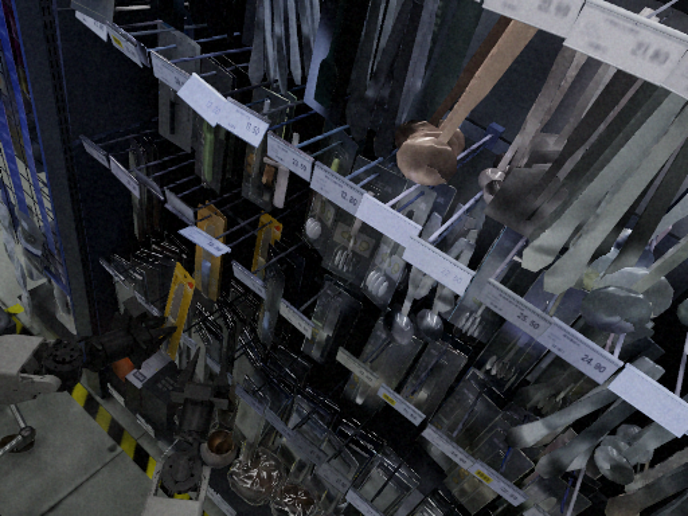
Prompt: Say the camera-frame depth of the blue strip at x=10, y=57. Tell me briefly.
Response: Estimated at 1027 mm.

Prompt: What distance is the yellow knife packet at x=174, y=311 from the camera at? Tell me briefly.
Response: Maybe 1008 mm.

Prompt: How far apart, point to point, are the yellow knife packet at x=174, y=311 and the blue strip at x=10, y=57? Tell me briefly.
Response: About 626 mm, straight-line.

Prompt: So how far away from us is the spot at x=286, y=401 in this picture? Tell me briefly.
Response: Depth: 1242 mm.

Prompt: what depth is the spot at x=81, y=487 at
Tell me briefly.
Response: 1613 mm.

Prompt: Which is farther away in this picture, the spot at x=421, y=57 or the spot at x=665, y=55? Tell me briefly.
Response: The spot at x=421, y=57.

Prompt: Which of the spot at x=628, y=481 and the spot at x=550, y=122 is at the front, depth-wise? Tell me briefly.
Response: Going with the spot at x=628, y=481.

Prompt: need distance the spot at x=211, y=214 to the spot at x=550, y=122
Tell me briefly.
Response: Straight line: 703 mm.

